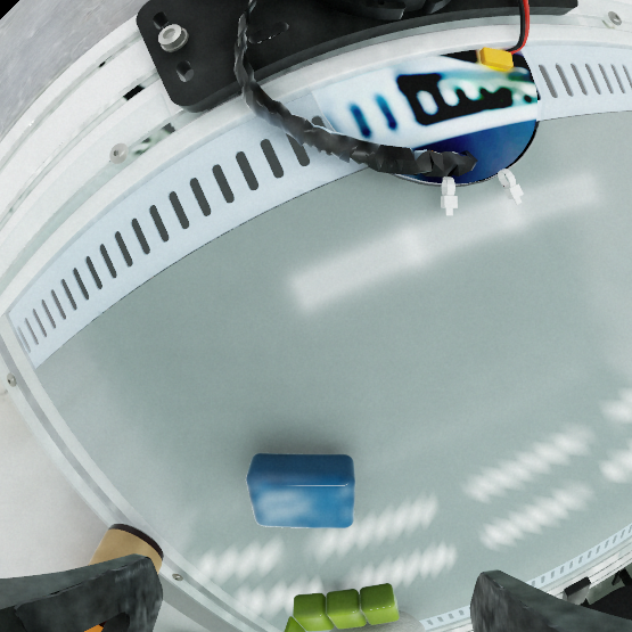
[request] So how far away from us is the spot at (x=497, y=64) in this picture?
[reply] Approx. 10.3 centimetres
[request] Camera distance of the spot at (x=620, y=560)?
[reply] Approx. 19.3 centimetres
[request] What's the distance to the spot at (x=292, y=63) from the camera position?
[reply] Approx. 11.0 centimetres
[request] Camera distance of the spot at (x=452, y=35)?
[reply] Approx. 10.2 centimetres
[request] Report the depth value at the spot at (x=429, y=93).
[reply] Approx. 11.3 centimetres
